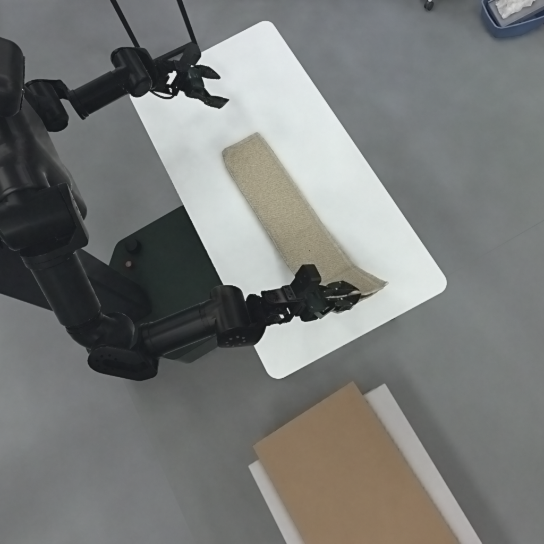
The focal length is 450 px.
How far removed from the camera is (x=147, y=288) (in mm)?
1928

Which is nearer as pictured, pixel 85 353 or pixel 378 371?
pixel 378 371

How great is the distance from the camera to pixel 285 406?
2.036m

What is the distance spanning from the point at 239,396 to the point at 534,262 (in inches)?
59.53

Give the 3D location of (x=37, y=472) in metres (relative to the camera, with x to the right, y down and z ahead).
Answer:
(-1.088, 0.928, 2.078)

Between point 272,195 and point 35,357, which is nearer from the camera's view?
point 272,195

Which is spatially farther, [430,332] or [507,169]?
[507,169]

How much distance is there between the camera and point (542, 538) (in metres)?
1.782

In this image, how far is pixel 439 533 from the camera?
1470mm

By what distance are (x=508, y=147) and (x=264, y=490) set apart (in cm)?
198.5

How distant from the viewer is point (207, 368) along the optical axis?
2.126 metres

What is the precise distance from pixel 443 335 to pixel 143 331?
1532mm

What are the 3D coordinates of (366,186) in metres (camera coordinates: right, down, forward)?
(0.305, -0.275, 1.442)

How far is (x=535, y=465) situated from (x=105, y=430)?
1.888 m

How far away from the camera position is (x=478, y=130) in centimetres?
231.9

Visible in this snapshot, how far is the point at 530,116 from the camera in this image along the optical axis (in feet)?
7.575

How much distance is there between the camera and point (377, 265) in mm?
1365
